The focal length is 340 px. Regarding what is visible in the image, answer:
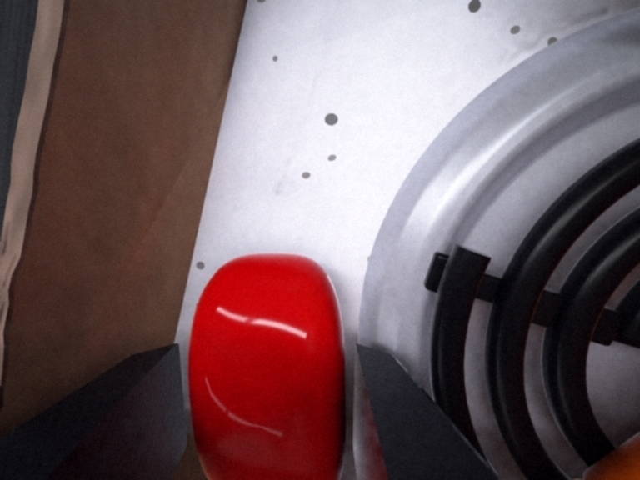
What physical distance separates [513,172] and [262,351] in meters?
0.061

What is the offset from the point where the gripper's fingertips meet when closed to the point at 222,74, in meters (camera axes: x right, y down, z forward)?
(-0.010, -0.071, 0.000)

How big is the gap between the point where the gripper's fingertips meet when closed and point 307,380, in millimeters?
22

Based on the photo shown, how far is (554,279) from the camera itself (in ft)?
0.240

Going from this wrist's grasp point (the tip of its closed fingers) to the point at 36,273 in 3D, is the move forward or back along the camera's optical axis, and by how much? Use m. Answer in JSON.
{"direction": "back", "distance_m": 0.025}

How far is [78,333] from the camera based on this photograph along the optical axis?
0.061 meters

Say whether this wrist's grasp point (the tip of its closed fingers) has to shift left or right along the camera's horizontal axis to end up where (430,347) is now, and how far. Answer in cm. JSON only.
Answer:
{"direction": "right", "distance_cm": 3.4}

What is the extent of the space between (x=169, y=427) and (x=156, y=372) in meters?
0.014

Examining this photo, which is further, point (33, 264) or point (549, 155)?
point (549, 155)

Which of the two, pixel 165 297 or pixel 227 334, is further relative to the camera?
pixel 165 297

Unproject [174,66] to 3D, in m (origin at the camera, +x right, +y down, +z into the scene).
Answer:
(-0.026, -0.031, 0.061)

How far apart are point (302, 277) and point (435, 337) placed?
2.8 cm

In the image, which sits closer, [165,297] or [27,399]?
[27,399]

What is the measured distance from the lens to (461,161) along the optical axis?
0.068 m

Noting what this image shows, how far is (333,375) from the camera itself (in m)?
0.059

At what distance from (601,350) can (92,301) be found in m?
0.105

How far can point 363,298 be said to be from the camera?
0.081 metres

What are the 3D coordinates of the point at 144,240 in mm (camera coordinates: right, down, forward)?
(-36, 0, 69)

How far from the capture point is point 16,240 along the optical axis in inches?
1.83

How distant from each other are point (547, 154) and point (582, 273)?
25mm

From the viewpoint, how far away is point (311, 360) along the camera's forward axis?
58 millimetres

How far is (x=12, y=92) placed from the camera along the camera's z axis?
68.5cm

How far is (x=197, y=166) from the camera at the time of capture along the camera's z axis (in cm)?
7.7

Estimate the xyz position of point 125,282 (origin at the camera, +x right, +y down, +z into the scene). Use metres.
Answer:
(-0.039, 0.008, 0.068)
